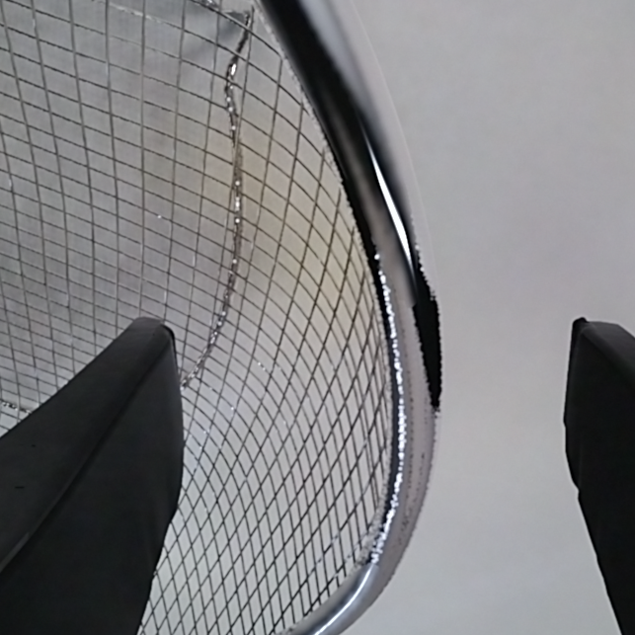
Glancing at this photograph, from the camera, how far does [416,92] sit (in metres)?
0.149

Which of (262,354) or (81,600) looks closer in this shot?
(81,600)

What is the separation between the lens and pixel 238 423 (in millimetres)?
269

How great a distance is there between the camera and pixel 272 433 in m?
0.268

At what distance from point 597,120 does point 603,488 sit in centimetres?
6.7

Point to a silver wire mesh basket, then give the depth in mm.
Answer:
(380, 174), 70 mm

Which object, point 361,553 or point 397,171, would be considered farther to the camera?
point 361,553

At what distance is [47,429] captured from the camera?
0.092m

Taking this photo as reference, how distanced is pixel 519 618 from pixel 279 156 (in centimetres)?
23.6

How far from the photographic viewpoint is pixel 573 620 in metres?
0.321

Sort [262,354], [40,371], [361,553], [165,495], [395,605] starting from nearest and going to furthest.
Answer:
[165,495] < [361,553] < [262,354] < [40,371] < [395,605]

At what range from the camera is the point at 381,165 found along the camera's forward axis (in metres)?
0.069

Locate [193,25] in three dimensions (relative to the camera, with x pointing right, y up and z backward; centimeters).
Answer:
(-2.2, 5.3, -15.1)

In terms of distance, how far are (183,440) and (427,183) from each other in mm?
72

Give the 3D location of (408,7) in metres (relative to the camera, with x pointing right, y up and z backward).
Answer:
(0.015, 0.051, -0.136)

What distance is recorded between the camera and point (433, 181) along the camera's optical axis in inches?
6.49

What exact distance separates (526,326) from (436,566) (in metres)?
0.151

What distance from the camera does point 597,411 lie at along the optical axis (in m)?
0.108
